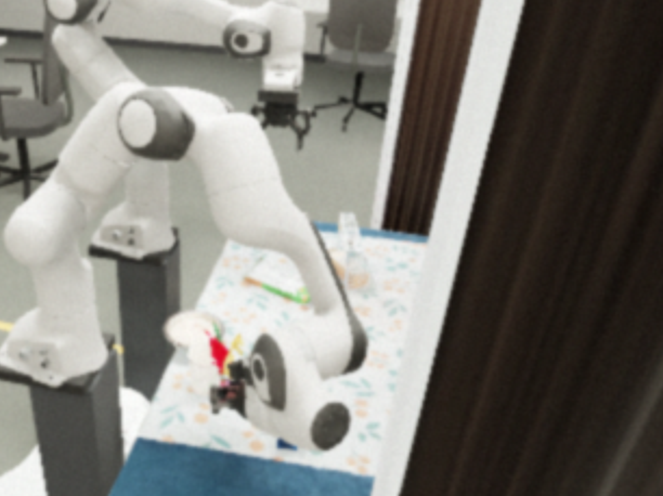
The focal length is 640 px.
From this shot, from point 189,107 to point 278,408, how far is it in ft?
1.470

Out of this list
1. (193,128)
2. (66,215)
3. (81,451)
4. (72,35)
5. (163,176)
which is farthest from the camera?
(163,176)

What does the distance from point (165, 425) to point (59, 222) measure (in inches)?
16.98

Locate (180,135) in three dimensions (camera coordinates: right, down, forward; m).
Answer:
(-0.210, -0.159, 0.883)

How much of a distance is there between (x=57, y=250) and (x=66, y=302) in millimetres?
156

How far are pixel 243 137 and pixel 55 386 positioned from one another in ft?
2.222

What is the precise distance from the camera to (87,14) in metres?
1.347

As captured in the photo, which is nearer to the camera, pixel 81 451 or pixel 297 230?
pixel 297 230

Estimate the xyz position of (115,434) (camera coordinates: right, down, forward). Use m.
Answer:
(-0.491, 0.429, 1.418)

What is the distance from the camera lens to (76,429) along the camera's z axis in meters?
1.281

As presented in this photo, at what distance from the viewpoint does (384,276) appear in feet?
5.682

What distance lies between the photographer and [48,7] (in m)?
1.315

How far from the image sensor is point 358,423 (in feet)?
4.122

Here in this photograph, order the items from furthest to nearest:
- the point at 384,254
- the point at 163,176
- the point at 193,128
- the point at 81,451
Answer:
the point at 384,254 → the point at 163,176 → the point at 81,451 → the point at 193,128

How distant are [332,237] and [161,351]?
0.595m

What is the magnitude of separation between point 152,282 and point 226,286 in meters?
0.237

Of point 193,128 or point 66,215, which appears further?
point 66,215

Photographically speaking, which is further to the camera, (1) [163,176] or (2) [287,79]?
(1) [163,176]

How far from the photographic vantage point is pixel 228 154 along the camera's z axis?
0.887 m

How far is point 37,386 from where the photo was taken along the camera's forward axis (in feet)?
3.968

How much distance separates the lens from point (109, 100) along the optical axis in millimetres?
965

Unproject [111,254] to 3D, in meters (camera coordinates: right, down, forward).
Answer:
(-0.579, 0.016, 1.638)

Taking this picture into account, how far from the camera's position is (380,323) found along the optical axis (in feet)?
5.073
